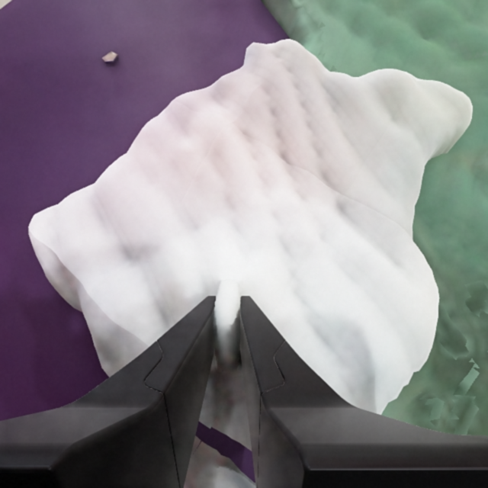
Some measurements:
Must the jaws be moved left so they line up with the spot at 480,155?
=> no
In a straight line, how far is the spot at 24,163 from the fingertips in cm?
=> The spot at 24,163 lies roughly 23.1 cm from the fingertips.
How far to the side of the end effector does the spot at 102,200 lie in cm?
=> Seen from the wrist camera, the spot at 102,200 is offset from the fingertips by 9.3 cm to the left.
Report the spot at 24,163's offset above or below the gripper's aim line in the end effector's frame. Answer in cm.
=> The up/down move of the end effector in its own frame that lines it up with the spot at 24,163 is 5.8 cm up.
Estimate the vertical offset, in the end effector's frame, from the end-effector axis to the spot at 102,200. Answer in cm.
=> The up/down offset of the spot at 102,200 from the tool axis, in gripper coordinates, is 3.3 cm up.
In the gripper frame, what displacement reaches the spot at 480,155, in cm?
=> The hand-frame displacement from the fingertips to the spot at 480,155 is 20.7 cm to the right, 6.4 cm up and 12.2 cm forward.
